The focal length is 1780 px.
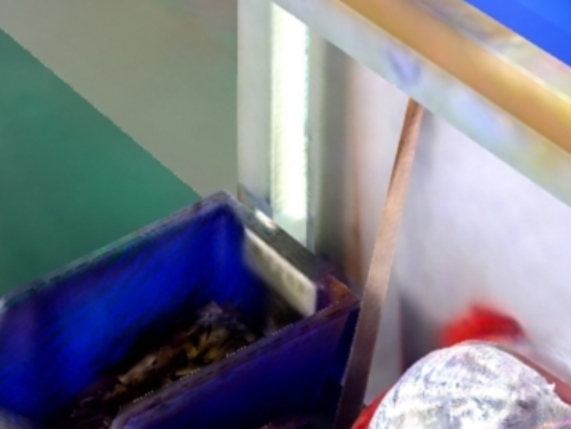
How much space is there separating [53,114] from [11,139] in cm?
4.0

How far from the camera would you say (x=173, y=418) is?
37.05 inches

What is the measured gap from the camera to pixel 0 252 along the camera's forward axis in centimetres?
115.8

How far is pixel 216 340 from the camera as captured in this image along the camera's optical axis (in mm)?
1041

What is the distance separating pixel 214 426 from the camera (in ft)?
3.19

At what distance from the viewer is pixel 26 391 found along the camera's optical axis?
1.01m

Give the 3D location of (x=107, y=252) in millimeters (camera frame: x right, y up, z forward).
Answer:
(-101, -22, 1009)

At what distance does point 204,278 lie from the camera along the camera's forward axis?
1.06m

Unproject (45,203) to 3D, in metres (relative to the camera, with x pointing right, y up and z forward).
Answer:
(-0.162, 0.008, 1.197)

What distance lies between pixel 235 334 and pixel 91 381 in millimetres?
90

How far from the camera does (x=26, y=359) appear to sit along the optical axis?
1.00 metres

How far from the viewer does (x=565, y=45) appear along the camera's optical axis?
1.421 feet

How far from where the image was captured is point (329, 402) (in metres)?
1.05

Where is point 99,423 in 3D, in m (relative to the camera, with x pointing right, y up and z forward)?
(-0.107, -0.121, 1.019)
